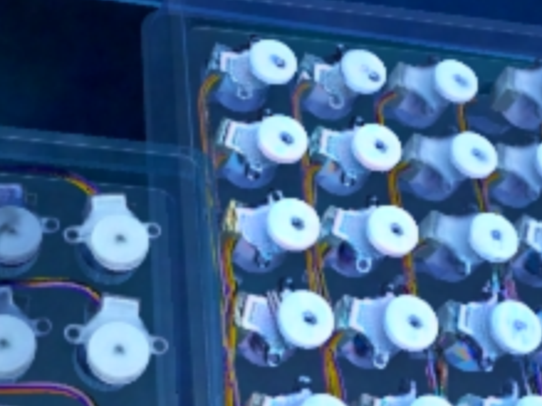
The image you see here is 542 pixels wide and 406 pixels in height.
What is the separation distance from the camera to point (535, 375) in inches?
15.54

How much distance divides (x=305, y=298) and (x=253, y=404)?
45 mm

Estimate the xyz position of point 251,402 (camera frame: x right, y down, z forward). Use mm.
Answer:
(-7, 73, 351)

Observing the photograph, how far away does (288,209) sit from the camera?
15.00 inches

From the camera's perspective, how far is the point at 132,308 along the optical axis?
1.147ft

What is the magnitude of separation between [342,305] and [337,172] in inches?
2.51

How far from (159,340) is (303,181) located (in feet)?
0.327

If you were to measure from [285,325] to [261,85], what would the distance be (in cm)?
11.6

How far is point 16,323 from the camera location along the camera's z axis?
12.73 inches

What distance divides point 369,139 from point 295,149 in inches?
1.41

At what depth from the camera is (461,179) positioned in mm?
429

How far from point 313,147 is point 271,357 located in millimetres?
97

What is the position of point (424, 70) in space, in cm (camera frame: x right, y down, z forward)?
(7.2, -6.3, 45.5)

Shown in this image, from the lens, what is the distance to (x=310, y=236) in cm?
37.8

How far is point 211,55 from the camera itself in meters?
0.426

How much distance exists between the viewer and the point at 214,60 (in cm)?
41.8

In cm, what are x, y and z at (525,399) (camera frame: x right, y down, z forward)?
(9.7, 7.5, 37.4)

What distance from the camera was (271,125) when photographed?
0.399 meters
